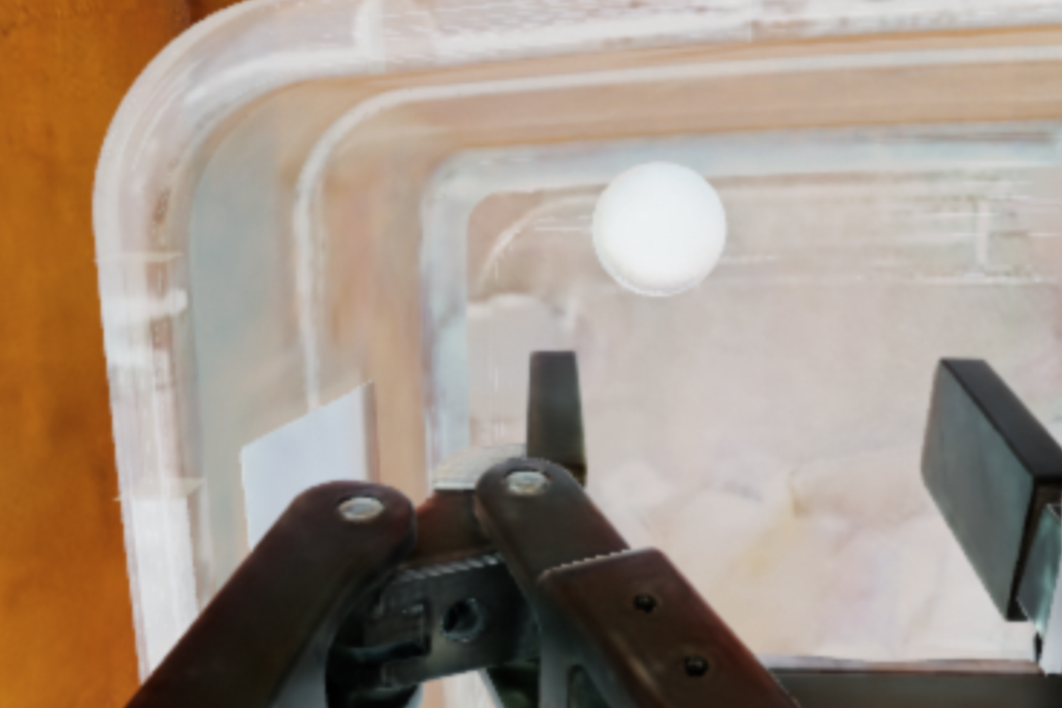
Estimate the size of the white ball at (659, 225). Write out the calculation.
Physical span ≈ 3.5 cm
Opposite edges: (659, 161), (659, 295)
Apparent span = 295 - 161 = 134 px
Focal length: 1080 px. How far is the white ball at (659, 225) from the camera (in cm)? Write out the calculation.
Distance from the camera = focal length × physical span / apparent span = 1080 × 3.5 / 134 = 28.2 cm
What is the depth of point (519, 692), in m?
0.124
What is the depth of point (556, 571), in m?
0.101
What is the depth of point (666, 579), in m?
0.099
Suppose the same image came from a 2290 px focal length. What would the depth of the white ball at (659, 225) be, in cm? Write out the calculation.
Distance from the camera = focal length × physical span / apparent span = 2290 × 3.5 / 134 = 59.8 cm
